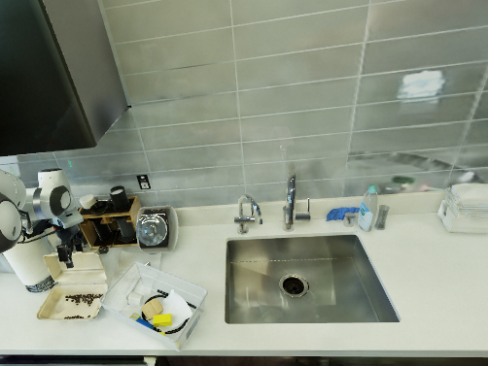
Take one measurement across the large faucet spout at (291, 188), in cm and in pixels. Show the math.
Real size: about 21.8 cm
Edge pixels: (291, 162), (291, 224)
Size in the image = 224 - 162 = 62 px
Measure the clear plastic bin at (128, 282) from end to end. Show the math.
Real size: about 33.1 cm
Edge pixels: (116, 279), (198, 323)
Size in the image = sqrt((198 - 116)^2 + (323 - 279)^2) = 93 px
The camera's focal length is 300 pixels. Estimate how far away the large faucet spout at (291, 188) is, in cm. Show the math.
Distance = focal length * real size / size in the image = 300 * 21.8 / 62 = 105.5 cm
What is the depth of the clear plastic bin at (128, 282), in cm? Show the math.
Distance = focal length * real size / size in the image = 300 * 33.1 / 93 = 106.8 cm
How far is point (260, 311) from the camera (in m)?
1.194
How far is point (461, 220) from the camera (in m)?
1.130
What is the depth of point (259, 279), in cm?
132.2
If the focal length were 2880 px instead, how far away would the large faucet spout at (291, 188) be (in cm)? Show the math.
Distance = focal length * real size / size in the image = 2880 * 21.8 / 62 = 1012.6 cm
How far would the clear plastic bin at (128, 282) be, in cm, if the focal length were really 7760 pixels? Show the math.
Distance = focal length * real size / size in the image = 7760 * 33.1 / 93 = 2761.9 cm
